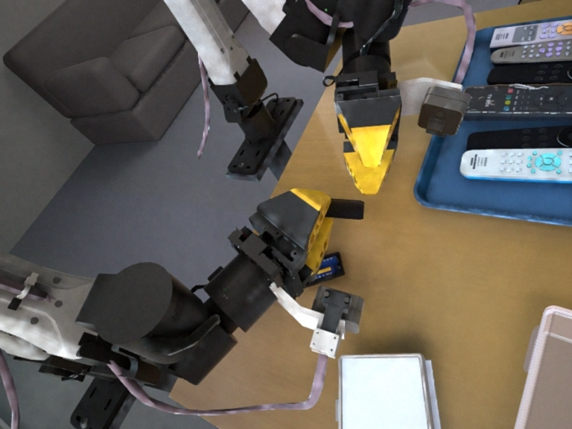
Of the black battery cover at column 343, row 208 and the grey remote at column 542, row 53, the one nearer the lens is the black battery cover.
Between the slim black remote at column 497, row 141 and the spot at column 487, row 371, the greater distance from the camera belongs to the slim black remote at column 497, row 141.
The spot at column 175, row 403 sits one hundred twenty-nine centimetres from the camera.
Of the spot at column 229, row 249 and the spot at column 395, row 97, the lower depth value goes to the spot at column 395, row 97.
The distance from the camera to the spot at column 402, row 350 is thirty-seven centimetres.
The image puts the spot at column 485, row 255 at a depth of thirty-nine centimetres.
